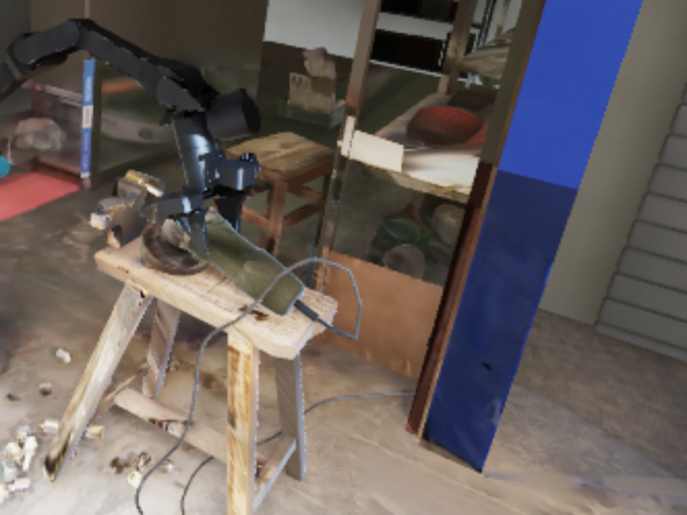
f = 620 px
Estimate the distance that separates the red mat at pixel (27, 189) and the angle grinder at pixel (245, 259). Measure in millimeters. about 1476 mm
I'm wondering how far point (162, 284) is from point (65, 460). Measure in millimeters. about 400 mm
Compute the depth of the red mat at pixel (27, 189) in camera coordinates. Measure in millimeters. about 1988 mm
Compute the depth of the angle grinder at pixel (245, 259) in camera coordinates. Measure in millimeters. about 899 mm
Point (201, 222) or point (150, 180), farther from camera? point (150, 180)
What is the distance between the camera and point (98, 358)? Measure in millimeters. about 995 mm
Ranking point (65, 460) and point (265, 278) by distance from the camera, which comes out farther? point (65, 460)
Who's closer to the camera, point (162, 284) or point (174, 431)? point (162, 284)
